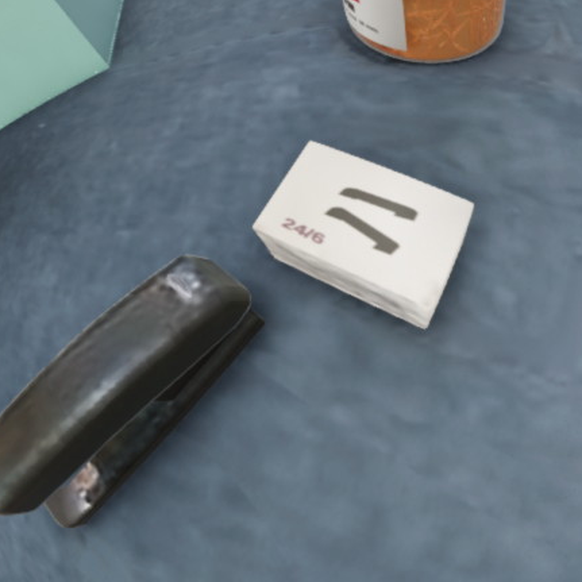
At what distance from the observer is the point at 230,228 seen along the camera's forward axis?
0.533 feet

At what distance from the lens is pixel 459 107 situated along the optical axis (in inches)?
5.99

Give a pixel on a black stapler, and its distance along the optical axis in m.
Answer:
[188,330], 0.111 m

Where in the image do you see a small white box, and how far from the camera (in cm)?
(384, 242), 11.5 cm

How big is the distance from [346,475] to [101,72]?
0.897 feet

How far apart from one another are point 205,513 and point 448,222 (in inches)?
4.97

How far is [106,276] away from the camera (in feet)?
0.56

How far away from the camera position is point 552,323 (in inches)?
4.74

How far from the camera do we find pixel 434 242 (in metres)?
0.11

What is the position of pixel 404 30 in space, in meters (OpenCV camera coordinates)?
(0.051, -0.109, 0.144)

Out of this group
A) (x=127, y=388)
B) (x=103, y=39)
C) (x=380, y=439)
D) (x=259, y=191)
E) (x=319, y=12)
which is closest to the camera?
(x=127, y=388)

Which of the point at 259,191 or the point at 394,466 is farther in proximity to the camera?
the point at 259,191

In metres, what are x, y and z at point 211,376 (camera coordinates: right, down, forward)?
(-0.027, 0.030, 0.137)

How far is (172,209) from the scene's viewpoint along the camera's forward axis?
0.17m

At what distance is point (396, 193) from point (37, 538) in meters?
0.21

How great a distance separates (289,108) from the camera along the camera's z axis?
0.571ft

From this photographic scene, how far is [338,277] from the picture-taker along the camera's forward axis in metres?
0.13

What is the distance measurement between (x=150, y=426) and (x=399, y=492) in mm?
87

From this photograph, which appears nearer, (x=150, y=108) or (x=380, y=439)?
(x=380, y=439)
